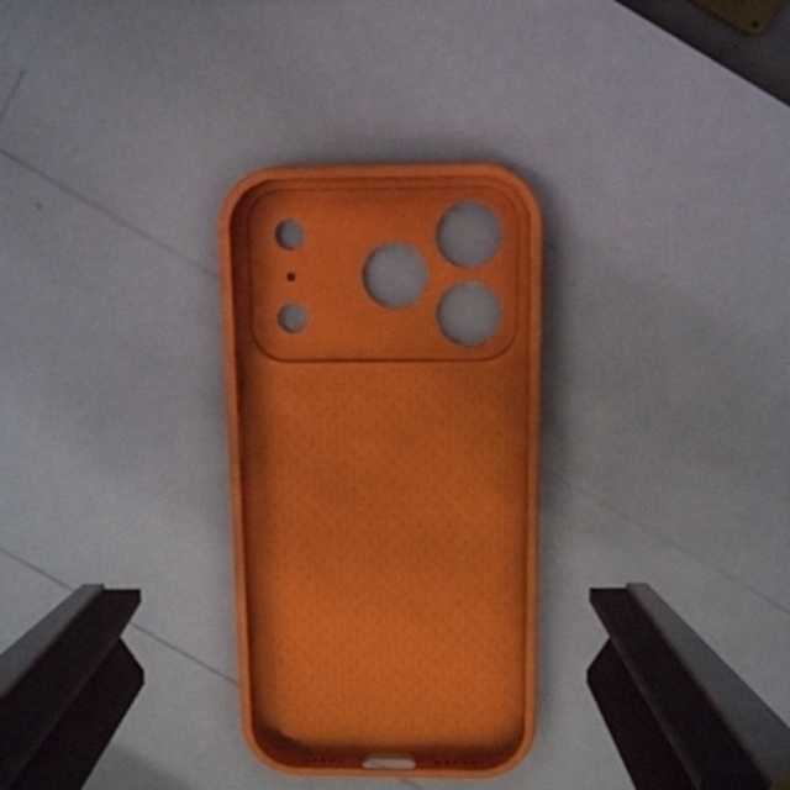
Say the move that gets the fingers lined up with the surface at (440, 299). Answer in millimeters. Move 17 millimetres to the right and 65 millimetres up to align with the surface at (440, 299).
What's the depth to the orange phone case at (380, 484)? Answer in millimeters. Looks like 228 millimetres.
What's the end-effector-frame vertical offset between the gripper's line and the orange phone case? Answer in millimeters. The orange phone case is 19 millimetres up.
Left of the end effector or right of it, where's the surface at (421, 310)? Right, as far as I can tell.
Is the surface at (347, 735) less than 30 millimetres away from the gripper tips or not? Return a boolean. False
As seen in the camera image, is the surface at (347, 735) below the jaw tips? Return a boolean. True.
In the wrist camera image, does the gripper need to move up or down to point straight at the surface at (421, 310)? Nudge it up.
